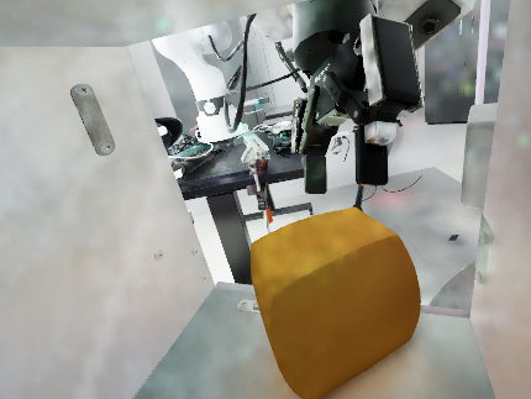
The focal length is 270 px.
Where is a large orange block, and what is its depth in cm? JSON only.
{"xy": [341, 260], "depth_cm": 14.9}
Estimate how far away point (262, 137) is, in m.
1.07
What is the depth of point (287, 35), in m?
0.29
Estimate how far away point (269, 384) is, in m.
0.19
